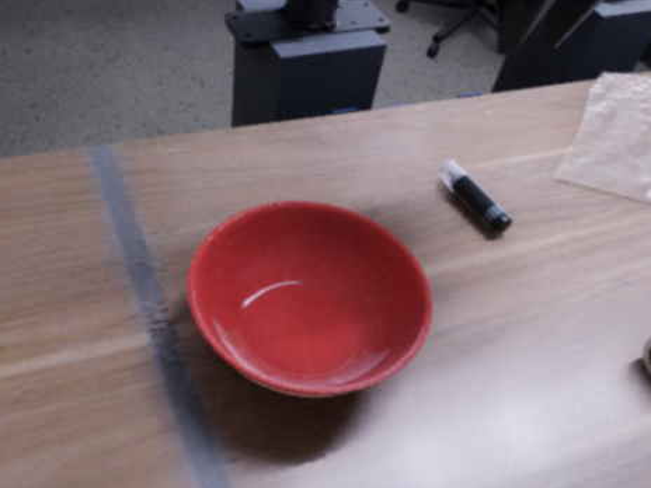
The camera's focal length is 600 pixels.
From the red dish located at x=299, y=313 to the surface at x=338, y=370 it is 56 millimetres.
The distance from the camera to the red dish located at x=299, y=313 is 436 millimetres.
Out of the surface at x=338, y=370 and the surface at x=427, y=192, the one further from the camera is the surface at x=427, y=192.
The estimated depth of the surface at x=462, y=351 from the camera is 442 millimetres.
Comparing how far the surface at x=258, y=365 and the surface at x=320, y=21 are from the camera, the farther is the surface at x=320, y=21.
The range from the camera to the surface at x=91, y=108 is 1961 millimetres.
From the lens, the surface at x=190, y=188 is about 518 millimetres away.
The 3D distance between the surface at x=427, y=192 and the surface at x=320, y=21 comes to 289 millimetres.
